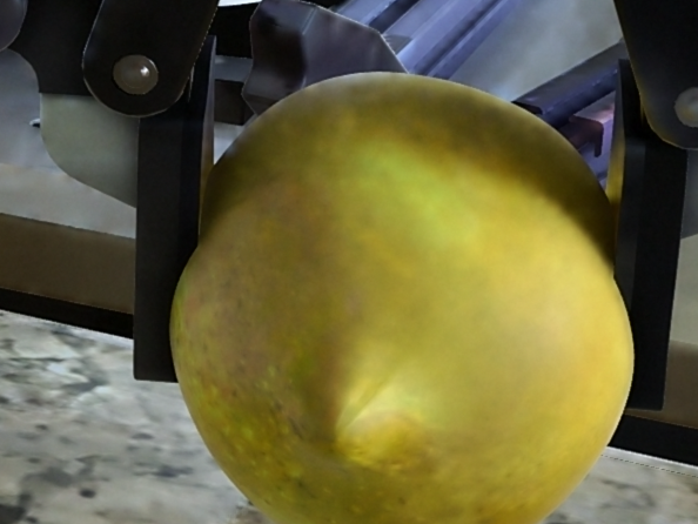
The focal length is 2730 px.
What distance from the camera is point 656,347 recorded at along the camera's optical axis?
323 mm

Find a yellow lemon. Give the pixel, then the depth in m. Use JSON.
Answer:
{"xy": [316, 370], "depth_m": 0.300}

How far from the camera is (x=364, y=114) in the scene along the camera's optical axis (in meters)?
0.316

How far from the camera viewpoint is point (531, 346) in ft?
0.998

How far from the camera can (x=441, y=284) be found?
0.991 ft

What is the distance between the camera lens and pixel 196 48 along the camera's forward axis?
0.302 metres

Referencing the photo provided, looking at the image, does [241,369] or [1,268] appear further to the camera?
[1,268]

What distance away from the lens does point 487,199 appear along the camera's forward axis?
309 mm

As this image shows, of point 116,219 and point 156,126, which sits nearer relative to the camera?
point 156,126

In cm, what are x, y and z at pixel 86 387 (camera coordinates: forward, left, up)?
(43.8, 4.2, -2.0)

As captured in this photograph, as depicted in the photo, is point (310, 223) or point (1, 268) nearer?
point (310, 223)

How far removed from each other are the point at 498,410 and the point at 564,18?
0.520 metres

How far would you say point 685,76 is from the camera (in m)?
0.301

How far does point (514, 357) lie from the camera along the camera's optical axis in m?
0.303

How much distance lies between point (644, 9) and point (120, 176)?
65mm

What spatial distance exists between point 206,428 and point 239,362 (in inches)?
0.52

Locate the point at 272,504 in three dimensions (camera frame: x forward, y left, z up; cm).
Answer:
(31.7, 0.9, -2.8)

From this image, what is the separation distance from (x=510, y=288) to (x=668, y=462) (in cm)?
13.2
